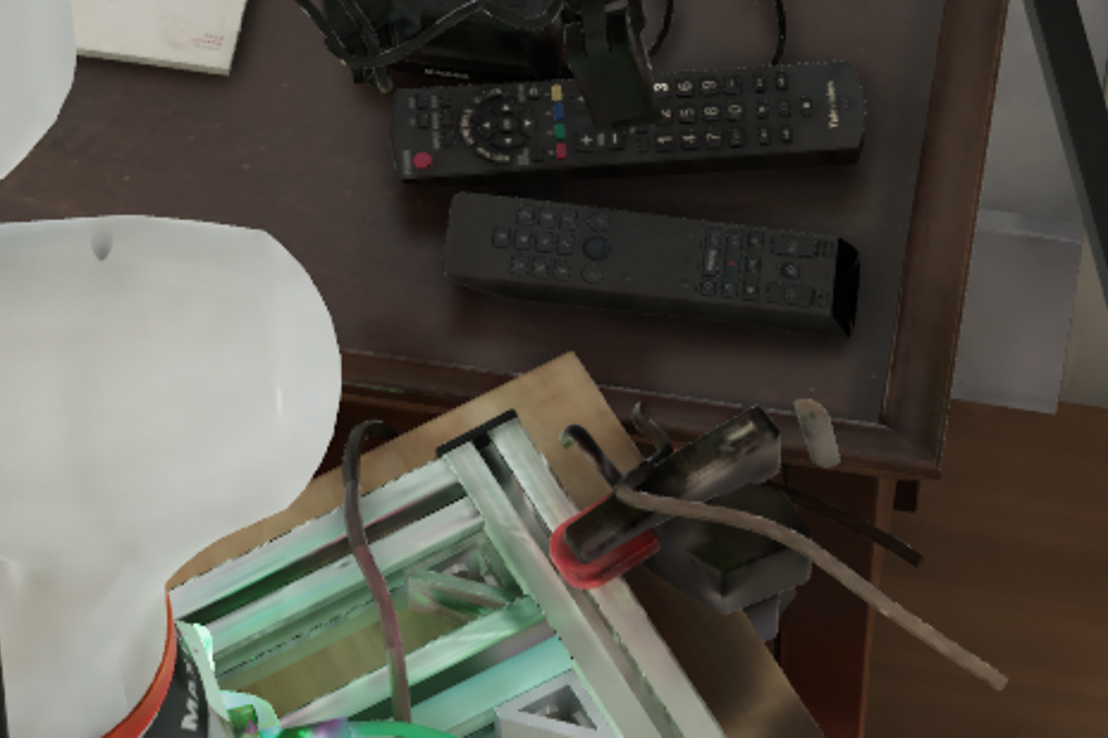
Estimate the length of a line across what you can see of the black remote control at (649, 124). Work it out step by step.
Actual size ≈ 21.2 cm
Endpoints: (391, 140), (864, 111)
Size in the image = √((864 - 391)² + (140 - 111)²) = 474 px
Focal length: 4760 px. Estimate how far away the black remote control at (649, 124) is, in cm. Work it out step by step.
Depth = focal length · actual size / size in the image = 4760 · 21.2 / 474 = 212.9 cm
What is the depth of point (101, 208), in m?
2.148
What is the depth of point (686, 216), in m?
2.131
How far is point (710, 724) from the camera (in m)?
1.886
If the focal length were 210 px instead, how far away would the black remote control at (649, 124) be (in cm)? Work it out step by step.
Depth = focal length · actual size / size in the image = 210 · 21.2 / 474 = 9.4 cm
